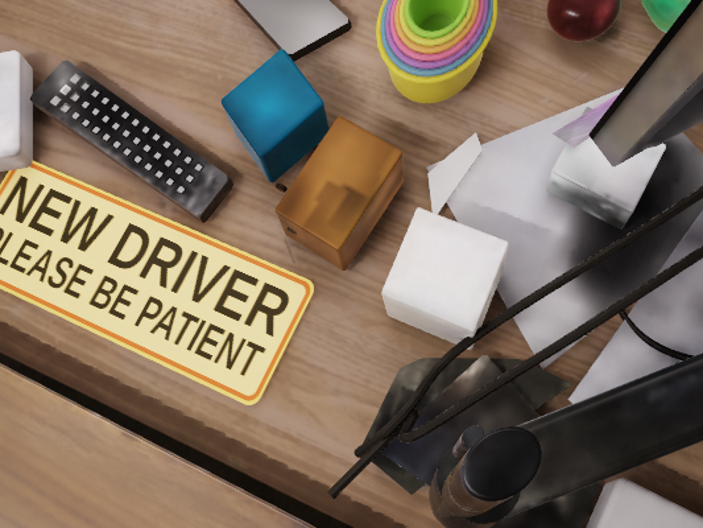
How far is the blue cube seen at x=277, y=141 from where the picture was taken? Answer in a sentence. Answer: The image puts the blue cube seen at x=277, y=141 at a depth of 63.0 centimetres.
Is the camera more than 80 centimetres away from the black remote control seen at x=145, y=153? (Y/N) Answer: N
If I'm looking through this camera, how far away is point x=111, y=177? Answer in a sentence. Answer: In camera coordinates, point x=111, y=177 has a depth of 69.0 centimetres.
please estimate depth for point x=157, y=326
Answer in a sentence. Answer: The distance from the camera to point x=157, y=326 is 64.8 centimetres.
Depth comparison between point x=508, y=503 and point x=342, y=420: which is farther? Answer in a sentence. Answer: Of point x=508, y=503 and point x=342, y=420, the one farther from the camera is point x=342, y=420.
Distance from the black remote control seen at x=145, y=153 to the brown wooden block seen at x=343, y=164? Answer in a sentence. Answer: As the crow flies, the brown wooden block seen at x=343, y=164 to the black remote control seen at x=145, y=153 is 16.2 centimetres.
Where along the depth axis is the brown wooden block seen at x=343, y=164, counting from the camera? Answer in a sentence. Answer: Judging by eye, the brown wooden block seen at x=343, y=164 is 62.1 centimetres from the camera.
